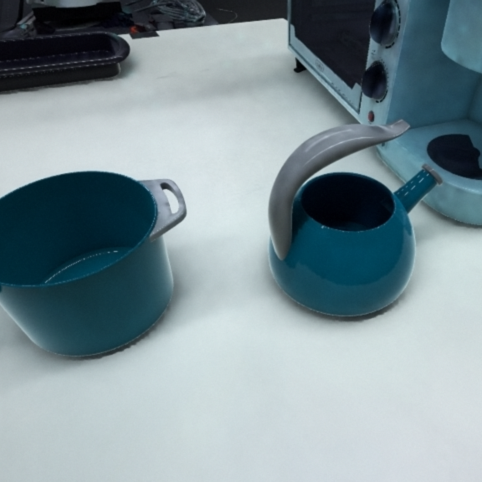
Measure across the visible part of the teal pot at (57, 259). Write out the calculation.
Actual span ~ 12.4 cm
Edge pixels: (41, 347), (62, 174)
Span in pixels = sqrt((62 - 41)**2 + (347 - 174)**2) = 174 px
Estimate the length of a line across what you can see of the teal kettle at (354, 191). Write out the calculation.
Actual span ~ 13.7 cm
Edge pixels: (314, 310), (378, 124)
Span in pixels = sqrt((378 - 314)**2 + (310 - 124)**2) = 197 px
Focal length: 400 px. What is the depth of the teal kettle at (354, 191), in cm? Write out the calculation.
Distance = focal length * actual span / span in pixels = 400 * 13.7 / 197 = 27.8 cm
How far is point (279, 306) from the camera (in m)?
0.315
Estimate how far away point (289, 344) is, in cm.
29.1
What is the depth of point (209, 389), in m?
0.265
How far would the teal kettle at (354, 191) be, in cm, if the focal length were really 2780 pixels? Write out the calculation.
Distance = focal length * actual span / span in pixels = 2780 * 13.7 / 197 = 193.3 cm
